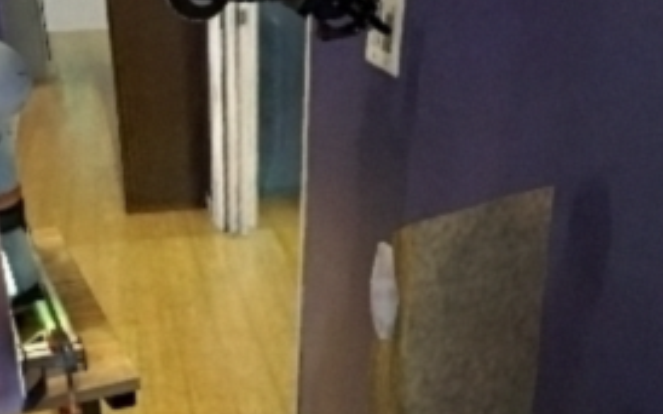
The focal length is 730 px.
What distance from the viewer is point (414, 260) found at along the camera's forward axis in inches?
21.74

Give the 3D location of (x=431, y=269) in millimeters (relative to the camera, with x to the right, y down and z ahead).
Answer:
(75, 49, 561)

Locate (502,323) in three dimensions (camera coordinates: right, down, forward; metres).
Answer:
(0.139, 0.097, 0.612)

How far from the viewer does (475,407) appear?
61.4 cm

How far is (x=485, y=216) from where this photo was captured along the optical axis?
577mm

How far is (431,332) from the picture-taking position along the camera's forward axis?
22.47 inches

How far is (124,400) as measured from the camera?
3.227 feet

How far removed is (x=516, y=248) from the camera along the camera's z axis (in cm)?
60.2

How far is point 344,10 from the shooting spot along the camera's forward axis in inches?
42.72

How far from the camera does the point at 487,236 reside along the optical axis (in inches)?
22.88

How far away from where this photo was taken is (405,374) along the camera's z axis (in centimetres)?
56.8

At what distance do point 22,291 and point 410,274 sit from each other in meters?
0.77

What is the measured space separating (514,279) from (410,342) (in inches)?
4.25

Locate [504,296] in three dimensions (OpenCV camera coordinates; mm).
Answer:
(139, 75, 607)
